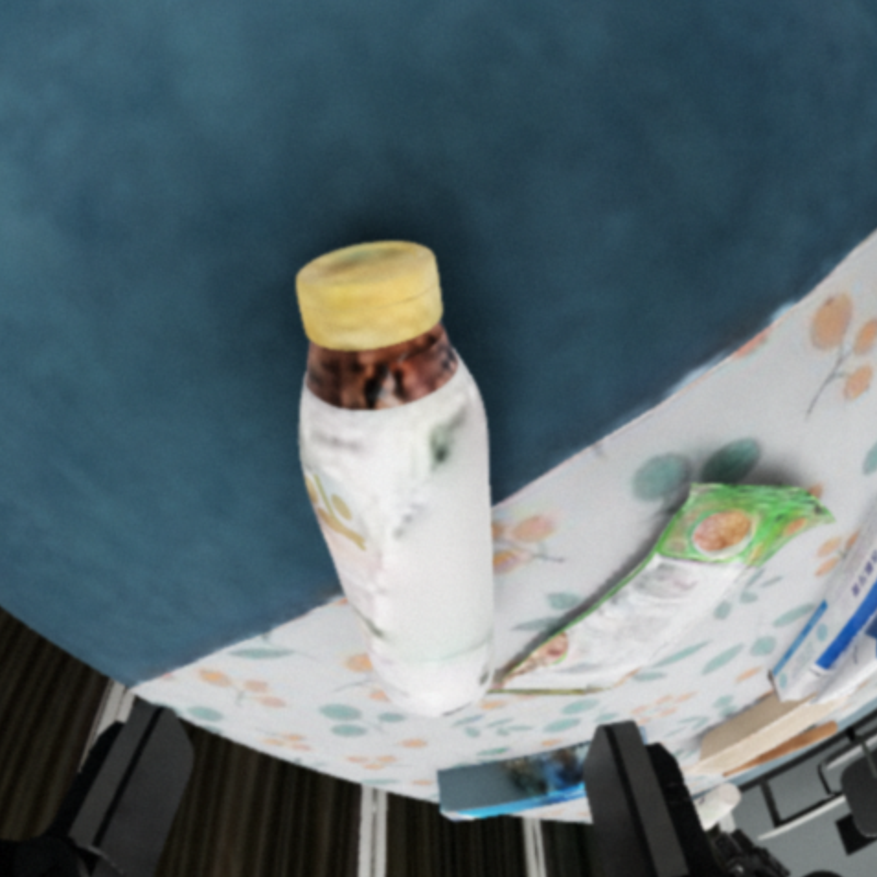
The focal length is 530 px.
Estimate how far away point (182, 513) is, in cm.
22.7
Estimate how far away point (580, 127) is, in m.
0.152
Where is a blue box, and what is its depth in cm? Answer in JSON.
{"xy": [501, 784], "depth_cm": 38.1}
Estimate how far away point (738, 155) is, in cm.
15.5
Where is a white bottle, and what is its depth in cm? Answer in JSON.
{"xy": [409, 414], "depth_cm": 13.8}
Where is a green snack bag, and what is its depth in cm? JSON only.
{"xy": [583, 649], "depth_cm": 26.3}
